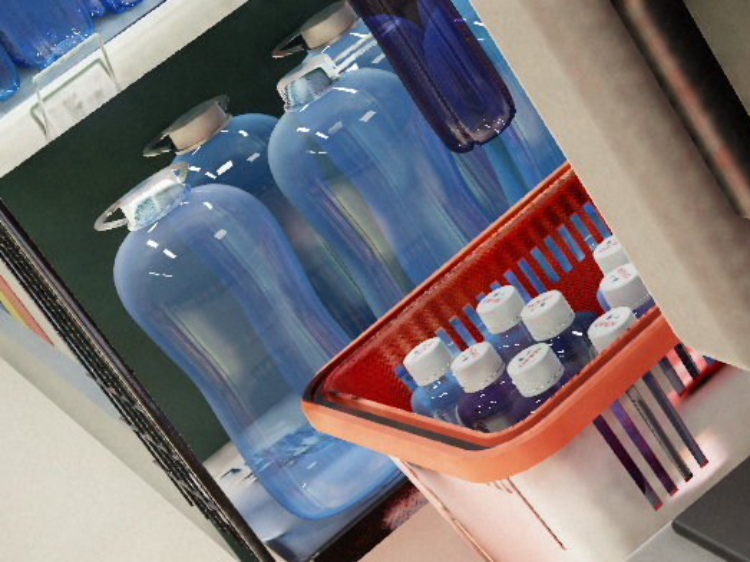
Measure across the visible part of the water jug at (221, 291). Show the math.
Physical span ≈ 28.9 cm
Endpoints: (140, 183), (371, 491)
Apparent span = √((371 − 140)² + (491 − 183)²) = 385 px
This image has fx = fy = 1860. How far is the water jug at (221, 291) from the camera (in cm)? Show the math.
Depth = focal length × physical span ÷ apparent span = 1860 × 28.9 ÷ 385 = 139.6 cm
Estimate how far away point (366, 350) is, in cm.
132.3
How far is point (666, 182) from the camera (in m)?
0.763
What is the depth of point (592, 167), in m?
0.800
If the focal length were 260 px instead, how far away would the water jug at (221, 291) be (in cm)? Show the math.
Depth = focal length × physical span ÷ apparent span = 260 × 28.9 ÷ 385 = 19.5 cm
